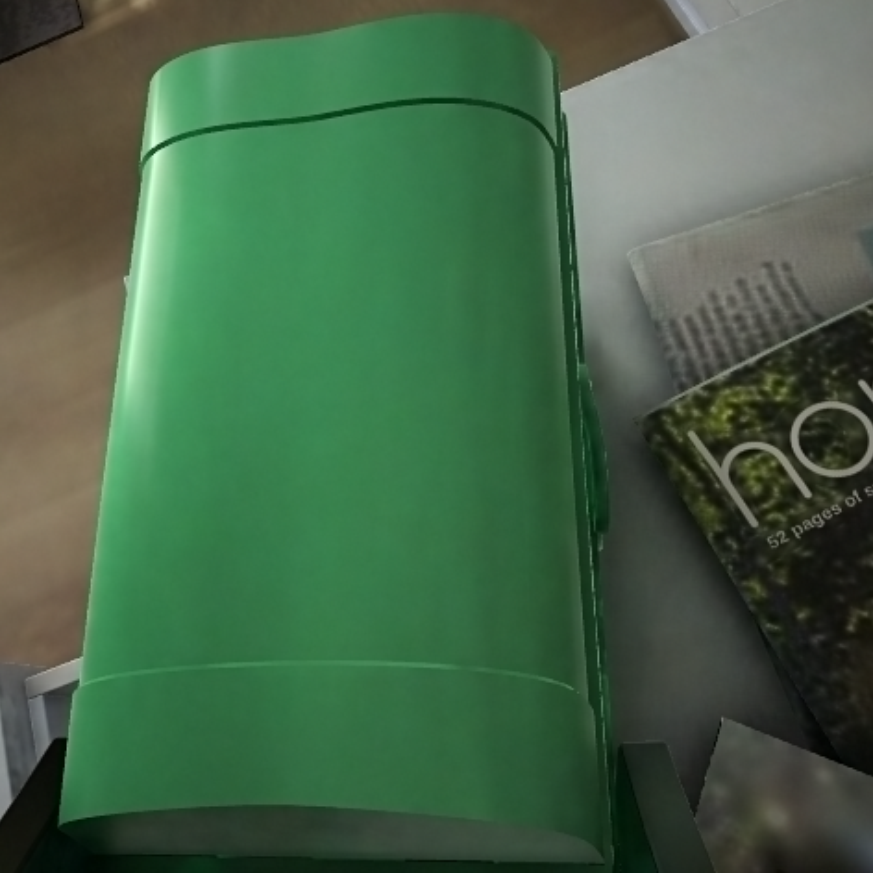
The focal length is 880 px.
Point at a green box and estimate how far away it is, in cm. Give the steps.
Location: (367, 250)
Endpoints: (107, 442), (604, 442)
Size in pixels = 604 - 107 = 497 px
Actual size ≈ 7.7 cm
Distance from the camera = focal length * actual size / size in pixels = 880 * 7.7 / 497 = 13.6 cm
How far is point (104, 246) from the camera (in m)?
1.027
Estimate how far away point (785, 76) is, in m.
0.237
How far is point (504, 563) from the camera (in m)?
0.114
